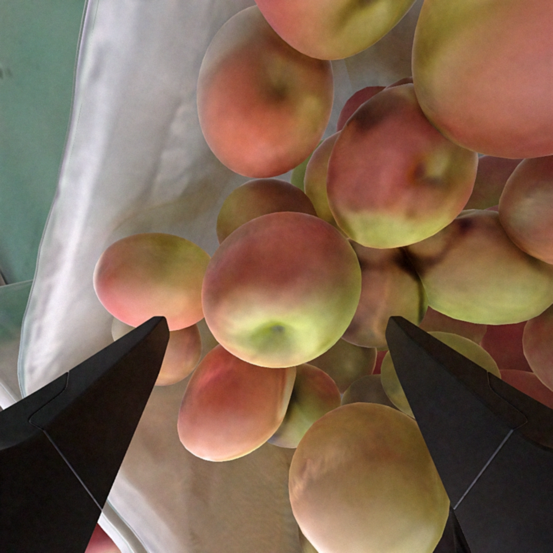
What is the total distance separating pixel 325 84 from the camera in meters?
0.127

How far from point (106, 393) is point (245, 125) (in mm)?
117

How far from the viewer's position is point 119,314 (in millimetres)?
135

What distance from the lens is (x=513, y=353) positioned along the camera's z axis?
0.205 metres

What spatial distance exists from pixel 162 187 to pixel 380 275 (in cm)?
14.3

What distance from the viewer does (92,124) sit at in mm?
116

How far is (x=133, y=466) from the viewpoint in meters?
0.166

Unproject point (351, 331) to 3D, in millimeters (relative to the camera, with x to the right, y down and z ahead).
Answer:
(45, 33, 161)

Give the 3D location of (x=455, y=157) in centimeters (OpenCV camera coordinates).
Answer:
(7.3, -4.8, 10.8)

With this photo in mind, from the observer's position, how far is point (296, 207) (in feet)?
0.549

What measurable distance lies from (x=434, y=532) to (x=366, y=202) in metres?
0.125

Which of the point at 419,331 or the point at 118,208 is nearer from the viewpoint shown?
the point at 419,331

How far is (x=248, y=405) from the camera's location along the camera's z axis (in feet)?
0.428

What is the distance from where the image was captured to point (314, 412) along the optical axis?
0.174m

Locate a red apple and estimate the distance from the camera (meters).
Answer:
(221, 428), 0.127 meters

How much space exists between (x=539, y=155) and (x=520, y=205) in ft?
0.087

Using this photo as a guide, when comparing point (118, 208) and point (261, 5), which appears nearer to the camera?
point (261, 5)

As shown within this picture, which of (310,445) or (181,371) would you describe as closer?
(310,445)
